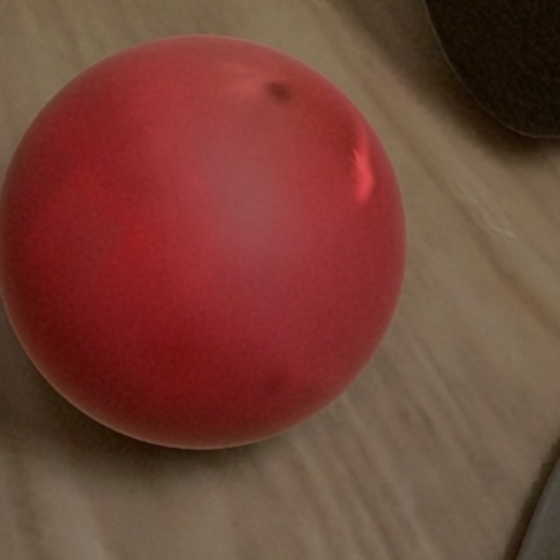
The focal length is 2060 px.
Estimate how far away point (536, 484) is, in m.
0.395
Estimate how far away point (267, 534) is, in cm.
38.2
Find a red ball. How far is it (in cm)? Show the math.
Position in the image: (255, 245)
Endpoints: (54, 95), (347, 388)
Size in the image = √((347 - 54)² + (388 - 95)²) = 414 px
Actual size ≈ 7.4 cm
Distance from the camera = focal length × actual size / size in the image = 2060 × 7.4 / 414 = 36.8 cm
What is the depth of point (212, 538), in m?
0.381
